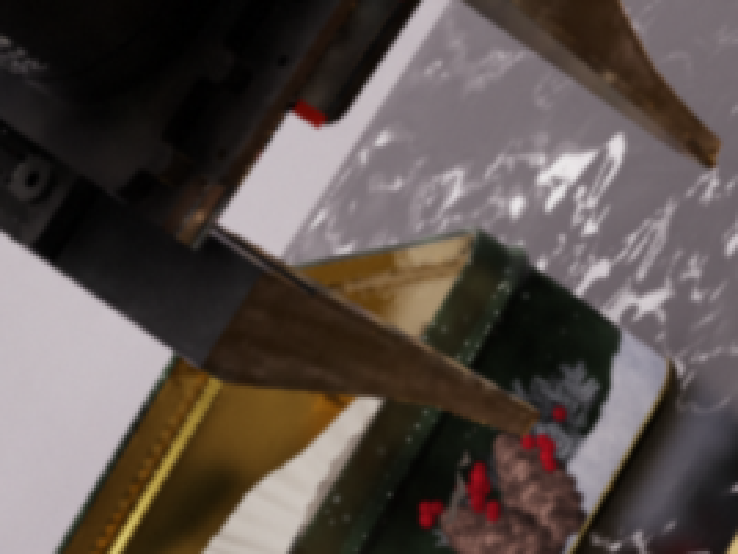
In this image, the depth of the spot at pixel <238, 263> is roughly 1.181 m.
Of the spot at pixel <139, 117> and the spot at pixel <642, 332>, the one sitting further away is the spot at pixel <642, 332>.
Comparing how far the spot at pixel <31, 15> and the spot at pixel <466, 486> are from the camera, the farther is the spot at pixel <466, 486>.
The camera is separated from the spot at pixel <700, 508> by 1.376 m.
